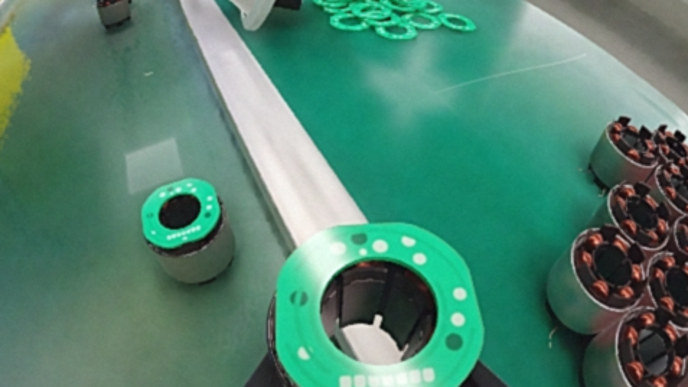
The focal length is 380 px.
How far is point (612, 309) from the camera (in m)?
0.128
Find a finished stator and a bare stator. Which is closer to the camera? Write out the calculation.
Finished stator: at (185, 207), depth: about 19.6 cm
Bare stator: at (600, 256), depth: about 15.6 cm
Depths: 15.6 < 19.6
Answer: bare stator
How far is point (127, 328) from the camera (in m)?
0.179
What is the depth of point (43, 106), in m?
0.320
